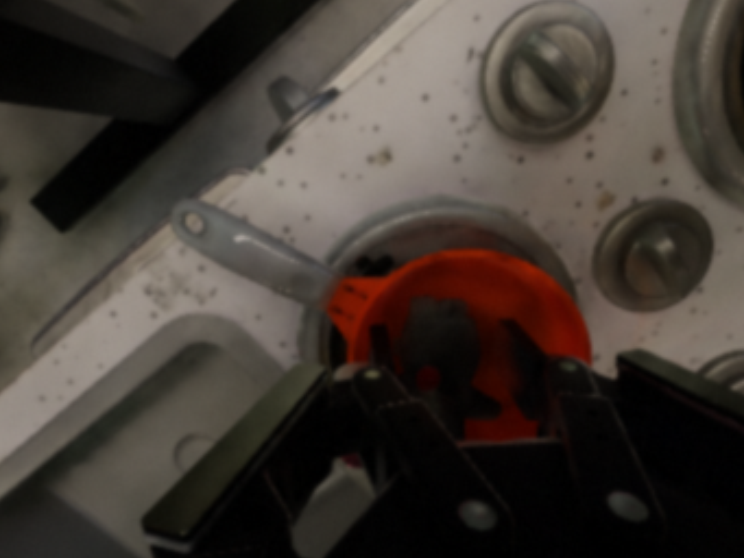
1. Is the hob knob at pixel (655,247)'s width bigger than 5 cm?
no
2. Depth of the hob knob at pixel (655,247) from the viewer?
Roughly 0.184 m from the viewpoint.
